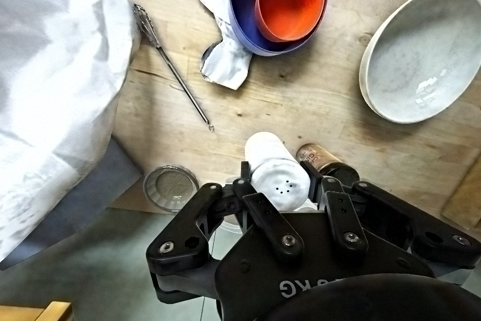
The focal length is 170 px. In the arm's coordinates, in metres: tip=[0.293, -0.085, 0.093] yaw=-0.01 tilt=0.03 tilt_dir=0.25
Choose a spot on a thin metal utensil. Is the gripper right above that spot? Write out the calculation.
Thin metal utensil: at (198, 108)
Spot straight below the gripper: (262, 146)
Offset right in the image ≈ -0.091 m
Offset up in the image ≈ 0.045 m
Image right, in the arm's axes = (cos(yaw), sin(yaw)) = (cos(-0.01), sin(-0.01)) = (1.000, -0.010)
Image up, in the arm's axes = (-sin(yaw), cos(yaw)) = (0.010, 1.000)
Move = offset right · image right + offset up · image up = -0.091 · (1.000, -0.010) + 0.045 · (0.010, 1.000) = (-0.091, 0.046) m
Goal = tip + move = (0.293, -0.085) + (-0.091, 0.046) = (0.202, -0.039) m
Distance to move = √((-0.091)² + 0.046²) = 0.102 m
Lined up (within 0.02 m)? 0.102 ≥ 0.02, so no
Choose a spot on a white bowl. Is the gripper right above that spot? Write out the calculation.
White bowl: at (421, 80)
Spot straight below the gripper: (262, 146)
Offset right in the image ≈ 0.235 m
Offset up in the image ≈ 0.086 m
Image right, in the arm's axes = (cos(yaw), sin(yaw)) = (cos(-0.01), sin(-0.01)) = (1.000, -0.010)
Image up, in the arm's axes = (-sin(yaw), cos(yaw)) = (0.010, 1.000)
Move = offset right · image right + offset up · image up = 0.235 · (1.000, -0.010) + 0.086 · (0.010, 1.000) = (0.236, 0.084) m
Goal = tip + move = (0.293, -0.085) + (0.236, 0.084) = (0.529, -0.001) m
Distance to move = √(0.236² + 0.084²) = 0.251 m
Lined up (within 0.02 m)? 0.251 ≥ 0.02, so no
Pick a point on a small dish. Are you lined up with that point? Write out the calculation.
Small dish: at (172, 194)
Spot straight below the gripper: (262, 146)
Offset right in the image ≈ -0.149 m
Offset up in the image ≈ -0.099 m
Image right, in the arm's axes = (cos(yaw), sin(yaw)) = (cos(-0.01), sin(-0.01)) = (1.000, -0.010)
Image up, in the arm's axes = (-sin(yaw), cos(yaw)) = (0.010, 1.000)
Move = offset right · image right + offset up · image up = -0.149 · (1.000, -0.010) + (-0.099) · (0.010, 1.000) = (-0.150, -0.098) m
Goal = tip + move = (0.293, -0.085) + (-0.150, -0.098) = (0.143, -0.183) m
Distance to move = √((-0.150)² + (-0.098)²) = 0.179 m
Lined up (within 0.02 m)? 0.179 ≥ 0.02, so no
